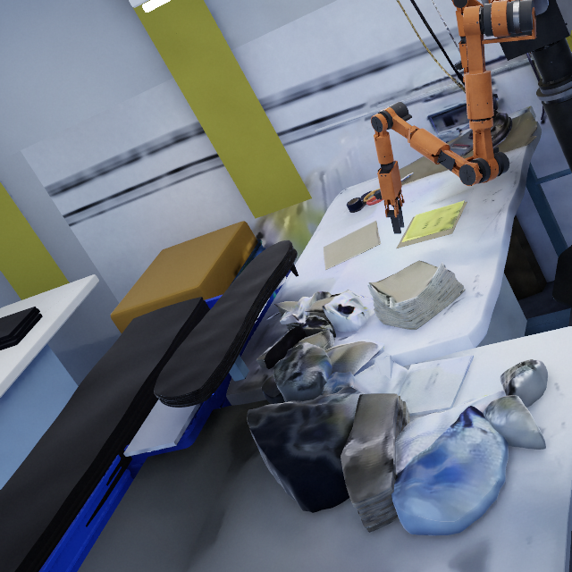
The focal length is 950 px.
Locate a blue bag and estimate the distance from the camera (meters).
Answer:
(474, 460), 1.874 meters

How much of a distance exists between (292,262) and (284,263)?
35 millimetres

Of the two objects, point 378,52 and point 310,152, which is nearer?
point 378,52

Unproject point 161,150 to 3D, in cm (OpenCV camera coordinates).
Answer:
(-54.6, -59.3, 416.2)

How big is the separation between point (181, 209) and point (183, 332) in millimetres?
1341

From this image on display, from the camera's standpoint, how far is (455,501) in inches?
71.20

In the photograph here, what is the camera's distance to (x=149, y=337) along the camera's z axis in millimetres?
3124

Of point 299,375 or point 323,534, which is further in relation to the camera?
point 299,375

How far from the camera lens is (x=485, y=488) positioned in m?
1.815

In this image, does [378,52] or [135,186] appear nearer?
[378,52]

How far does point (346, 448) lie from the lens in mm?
2055

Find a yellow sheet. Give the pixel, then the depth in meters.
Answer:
(448, 214), 2.937 meters

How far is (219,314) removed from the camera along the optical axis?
107.45 inches

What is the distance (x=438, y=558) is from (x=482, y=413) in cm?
35.5

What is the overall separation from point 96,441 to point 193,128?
5.842 ft

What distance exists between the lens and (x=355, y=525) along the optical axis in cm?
195.9

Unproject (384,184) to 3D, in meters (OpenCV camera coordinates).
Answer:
(0.274, -0.282, 2.639)

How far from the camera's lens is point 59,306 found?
4185 mm

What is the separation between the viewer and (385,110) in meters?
2.580
